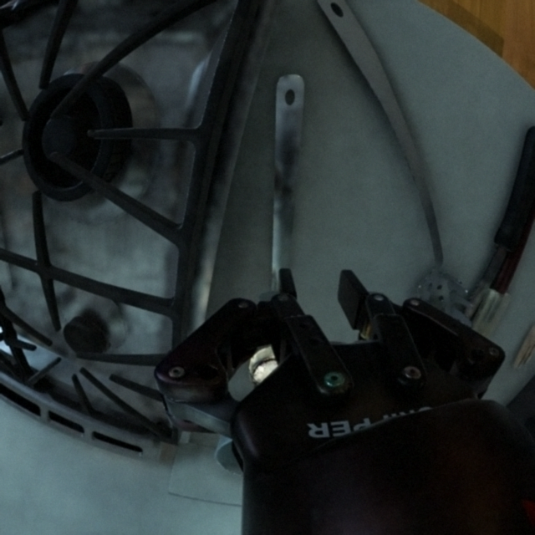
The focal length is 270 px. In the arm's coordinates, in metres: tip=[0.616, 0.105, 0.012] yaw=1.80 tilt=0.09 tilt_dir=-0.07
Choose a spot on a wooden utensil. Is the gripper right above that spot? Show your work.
Wooden utensil: pixel (528, 348)
Spot straight below the gripper: (304, 248)
Error right in the image ≈ 0.401 m
Error up in the image ≈ -0.149 m
Image right, in the arm's axes = (cos(yaw), sin(yaw)) = (cos(1.80), sin(1.80)) = (-0.227, 0.974)
Image up, in the arm's axes = (-sin(yaw), cos(yaw)) = (-0.974, -0.227)
Move = error right × image right + error up × image up = 0.401 × (-0.227, 0.974) + (-0.149) × (-0.974, -0.227) = (0.054, 0.424) m
New position = tip + move = (0.616, 0.105) + (0.054, 0.424) = (0.670, 0.529) m
Length of the move = √(0.054² + 0.424²) = 0.427 m
Lined up (within 0.02 m)? 0.427 ≥ 0.02, so no
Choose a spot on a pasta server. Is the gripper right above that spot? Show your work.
Pasta server: pixel (354, 43)
Spot straight below the gripper: (304, 248)
Error right in the image ≈ 0.029 m
Error up in the image ≈ 0.167 m
Image right, in the arm's axes = (cos(yaw), sin(yaw)) = (cos(1.80), sin(1.80)) = (-0.227, 0.974)
Image up, in the arm's axes = (-sin(yaw), cos(yaw)) = (-0.974, -0.227)
Move = error right × image right + error up × image up = 0.029 × (-0.227, 0.974) + 0.167 × (-0.974, -0.227) = (-0.169, -0.010) m
New position = tip + move = (0.616, 0.105) + (-0.169, -0.010) = (0.447, 0.095) m
Length of the move = √((-0.169)² + (-0.010)²) = 0.169 m
Lined up (within 0.02 m)? 0.169 ≥ 0.02, so no
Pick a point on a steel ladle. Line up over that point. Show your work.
Steel ladle: pixel (284, 165)
Spot straight below the gripper: (304, 248)
Error right in the image ≈ -0.019 m
Error up in the image ≈ 0.068 m
Image right, in the arm's axes = (cos(yaw), sin(yaw)) = (cos(1.80), sin(1.80)) = (-0.227, 0.974)
Image up, in the arm's axes = (-sin(yaw), cos(yaw)) = (-0.974, -0.227)
Move = error right × image right + error up × image up = -0.019 × (-0.227, 0.974) + 0.068 × (-0.974, -0.227) = (-0.062, -0.034) m
New position = tip + move = (0.616, 0.105) + (-0.062, -0.034) = (0.554, 0.071) m
Length of the move = √((-0.062)² + (-0.034)²) = 0.071 m
Lined up already (within 0.02 m)? 0.071 ≥ 0.02, so no
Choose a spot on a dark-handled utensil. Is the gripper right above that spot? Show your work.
Dark-handled utensil: pixel (516, 206)
Spot straight below the gripper: (304, 248)
Error right in the image ≈ 0.213 m
Error up in the image ≈ 0.062 m
Image right, in the arm's axes = (cos(yaw), sin(yaw)) = (cos(1.80), sin(1.80)) = (-0.227, 0.974)
Image up, in the arm's axes = (-sin(yaw), cos(yaw)) = (-0.974, -0.227)
Move = error right × image right + error up × image up = 0.213 × (-0.227, 0.974) + 0.062 × (-0.974, -0.227) = (-0.109, 0.193) m
New position = tip + move = (0.616, 0.105) + (-0.109, 0.193) = (0.507, 0.298) m
Length of the move = √((-0.109)² + 0.193²) = 0.222 m
Lined up (within 0.02 m)? 0.222 ≥ 0.02, so no
